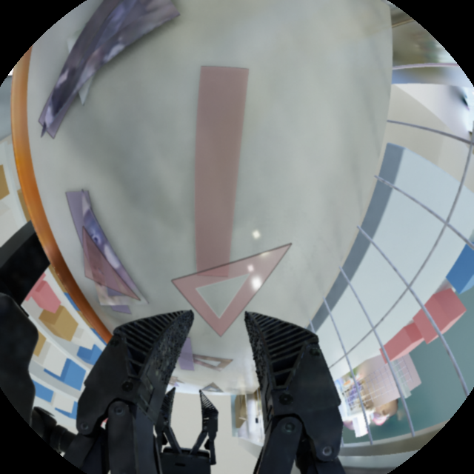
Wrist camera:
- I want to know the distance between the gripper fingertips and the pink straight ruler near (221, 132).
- 0.110 m
